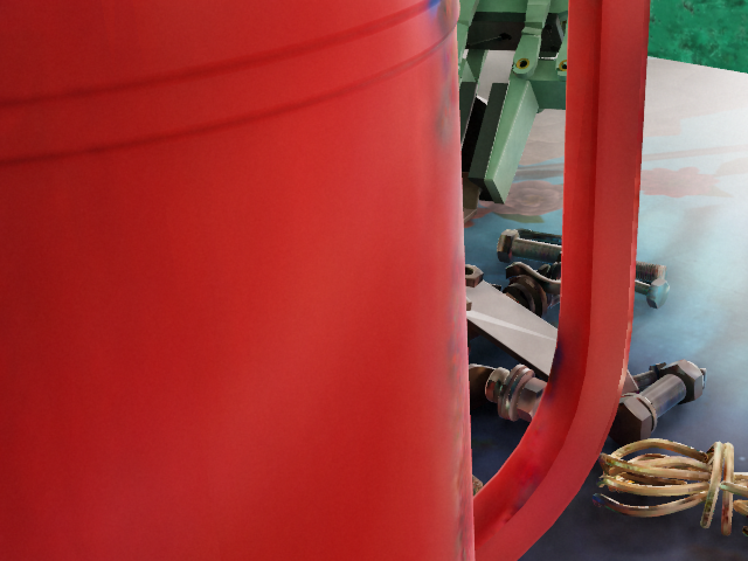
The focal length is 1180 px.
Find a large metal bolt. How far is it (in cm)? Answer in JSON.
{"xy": [506, 246], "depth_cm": 47.0}
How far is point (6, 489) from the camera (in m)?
0.149
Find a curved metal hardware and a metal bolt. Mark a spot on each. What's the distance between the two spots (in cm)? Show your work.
Curved metal hardware: pixel (514, 269), depth ≈ 42.7 cm
Metal bolt: pixel (662, 290), depth ≈ 42.9 cm
Difference in the image plane ≈ 5.4 cm
Depth difference = 42.9 − 42.7 = 0.2 cm
Straight-line distance = √(difference in the image plane² + depth difference²) = √(5.4² + 0.2²) = 5.4 cm
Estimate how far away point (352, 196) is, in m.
0.151
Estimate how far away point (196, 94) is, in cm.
13.3
